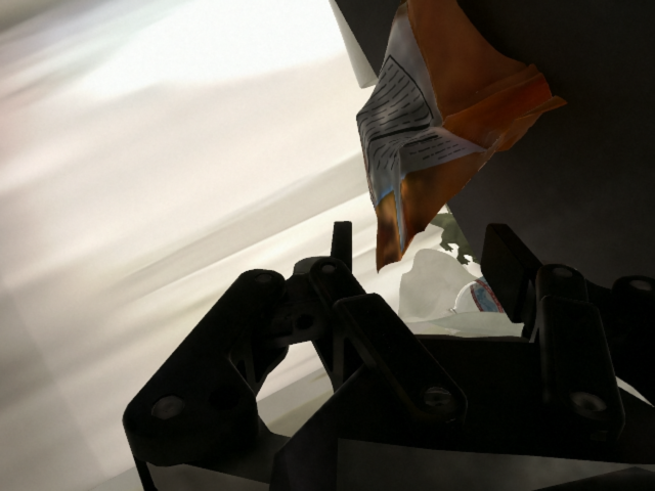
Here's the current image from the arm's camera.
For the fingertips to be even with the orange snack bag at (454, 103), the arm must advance 2.0 centimeters.
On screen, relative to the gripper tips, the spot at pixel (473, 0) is higher.
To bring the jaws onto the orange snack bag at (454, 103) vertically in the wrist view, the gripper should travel 5.1 centimeters up.
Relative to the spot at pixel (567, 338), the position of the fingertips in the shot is higher.
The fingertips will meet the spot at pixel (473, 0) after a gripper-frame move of 2.3 centimeters right, 8.8 centimeters up and 4.7 centimeters forward.
